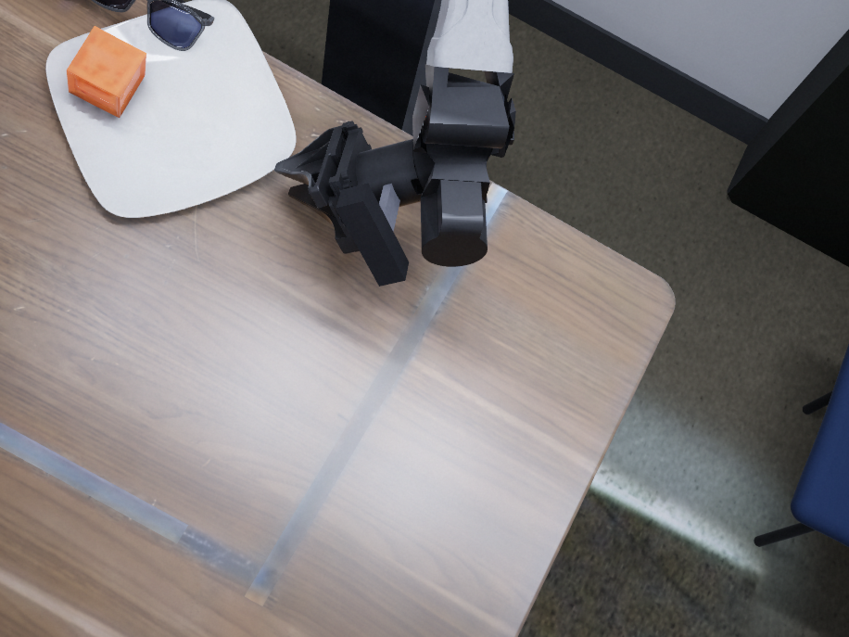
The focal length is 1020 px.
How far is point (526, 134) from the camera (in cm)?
214.2
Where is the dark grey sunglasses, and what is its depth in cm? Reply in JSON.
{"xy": [185, 22], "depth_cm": 103.3}
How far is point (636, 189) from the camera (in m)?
2.145
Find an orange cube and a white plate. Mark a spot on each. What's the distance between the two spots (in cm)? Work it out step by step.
Orange cube: at (107, 68), depth ~ 97.3 cm
White plate: at (191, 144), depth ~ 102.7 cm
Offset across the image ~ 9.2 cm
Depth offset = 102.7 - 97.3 = 5.4 cm
Total distance = sqrt(offset across the image**2 + depth offset**2) = sqrt(9.2**2 + 5.4**2) = 10.7 cm
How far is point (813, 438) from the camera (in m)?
2.012
